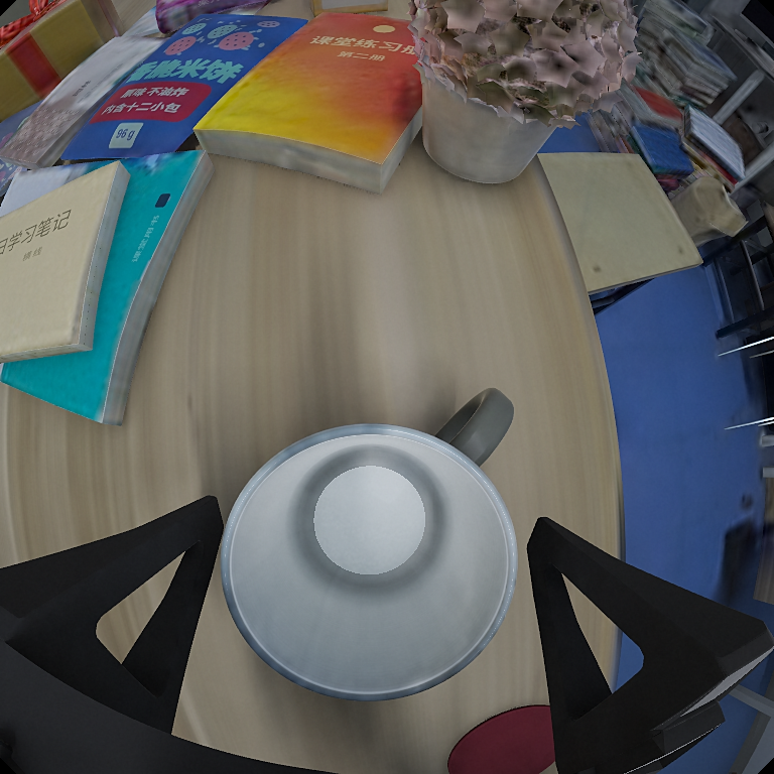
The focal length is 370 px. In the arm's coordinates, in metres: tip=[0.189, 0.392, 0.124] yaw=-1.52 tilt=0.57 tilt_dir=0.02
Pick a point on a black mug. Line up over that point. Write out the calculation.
Black mug: at (419, 582)
Where the gripper would land: (374, 501)
Gap right in the image ≈ 0.023 m
Gap up in the image ≈ -0.036 m
Image right, in the arm's axes = (cos(yaw), sin(yaw)) = (cos(-1.52), sin(-1.52)) = (0.051, -0.999)
Image up, in the arm's axes = (-sin(yaw), cos(yaw)) = (0.999, 0.051)
Move = gap right * image right + gap up * image up = 0.023 * (0.051, -0.999) + (-0.036) * (0.999, 0.051) = (-0.035, -0.025) m
Target = tip + move = (0.189, 0.392) + (-0.035, -0.025) = (0.154, 0.367) m
Length of the move = sqrt((-0.035)^2 + (-0.025)^2) = 0.043 m
Lined up already (within 0.02 m)? 0.043 >= 0.02, so no
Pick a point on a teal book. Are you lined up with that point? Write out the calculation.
Teal book: at (120, 341)
Where the gripper would land: (374, 501)
Gap right in the image ≈ -0.152 m
Gap up in the image ≈ 0.071 m
Image right, in the arm's axes = (cos(yaw), sin(yaw)) = (cos(-1.52), sin(-1.52)) = (0.051, -0.999)
Image up, in the arm's axes = (-sin(yaw), cos(yaw)) = (0.999, 0.051)
Move = gap right * image right + gap up * image up = -0.152 * (0.051, -0.999) + 0.071 * (0.999, 0.051) = (0.063, 0.155) m
Target = tip + move = (0.189, 0.392) + (0.063, 0.155) = (0.252, 0.547) m
Length of the move = sqrt(0.063^2 + 0.155^2) = 0.167 m
Lined up (within 0.02 m)? 0.167 >= 0.02, so no
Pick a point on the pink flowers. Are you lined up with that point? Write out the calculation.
Pink flowers: at (539, 87)
Where the gripper would land: (374, 501)
Gap right in the image ≈ 0.063 m
Gap up in the image ≈ 0.186 m
Image right, in the arm's axes = (cos(yaw), sin(yaw)) = (cos(-1.52), sin(-1.52)) = (0.051, -0.999)
Image up, in the arm's axes = (-sin(yaw), cos(yaw)) = (0.999, 0.051)
Move = gap right * image right + gap up * image up = 0.063 * (0.051, -0.999) + 0.186 * (0.999, 0.051) = (0.189, -0.053) m
Target = tip + move = (0.189, 0.392) + (0.189, -0.053) = (0.378, 0.339) m
Length of the move = sqrt(0.189^2 + (-0.053)^2) = 0.196 m
Lined up (within 0.02 m)? 0.196 >= 0.02, so no
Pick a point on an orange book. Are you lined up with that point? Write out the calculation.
Orange book: at (328, 114)
Where the gripper would land: (374, 501)
Gap right in the image ≈ -0.047 m
Gap up in the image ≈ 0.234 m
Image right, in the arm's axes = (cos(yaw), sin(yaw)) = (cos(-1.52), sin(-1.52)) = (0.051, -0.999)
Image up, in the arm's axes = (-sin(yaw), cos(yaw)) = (0.999, 0.051)
Move = gap right * image right + gap up * image up = -0.047 * (0.051, -0.999) + 0.234 * (0.999, 0.051) = (0.231, 0.059) m
Target = tip + move = (0.189, 0.392) + (0.231, 0.059) = (0.420, 0.451) m
Length of the move = sqrt(0.231^2 + 0.059^2) = 0.238 m
Lined up (within 0.02 m)? 0.238 >= 0.02, so no
